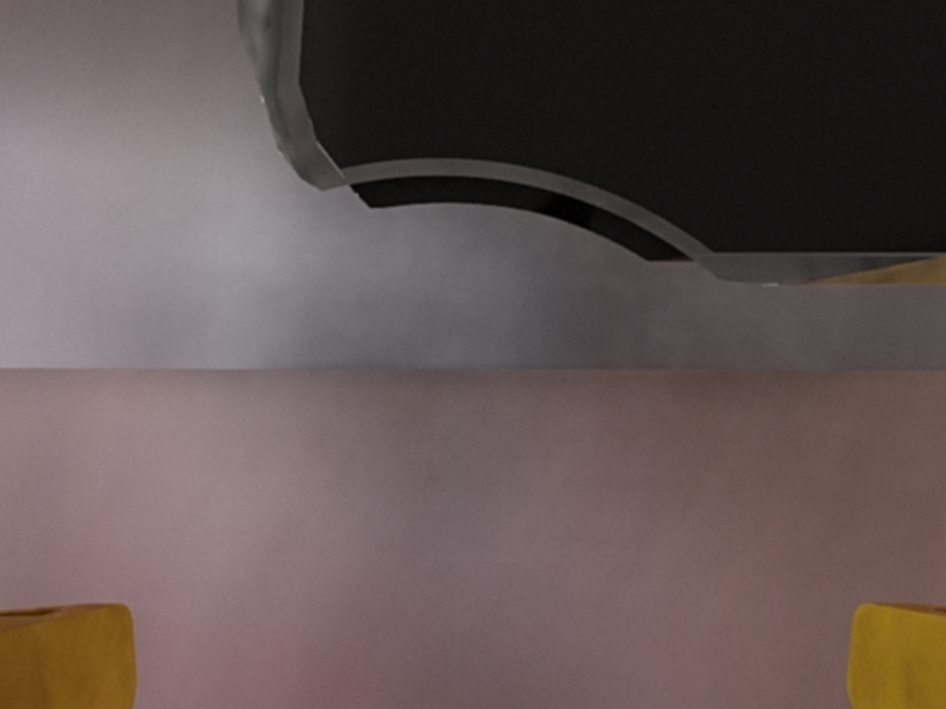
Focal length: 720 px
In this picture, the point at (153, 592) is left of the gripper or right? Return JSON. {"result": "left"}
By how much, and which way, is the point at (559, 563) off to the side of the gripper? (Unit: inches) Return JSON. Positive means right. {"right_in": 0.9}
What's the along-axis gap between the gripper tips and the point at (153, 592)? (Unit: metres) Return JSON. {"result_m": 0.076}
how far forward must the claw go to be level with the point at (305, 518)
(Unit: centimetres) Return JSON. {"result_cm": 7.6}
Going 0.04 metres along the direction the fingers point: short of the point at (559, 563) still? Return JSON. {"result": true}
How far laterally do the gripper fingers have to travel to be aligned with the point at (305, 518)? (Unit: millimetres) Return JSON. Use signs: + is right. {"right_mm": -39}
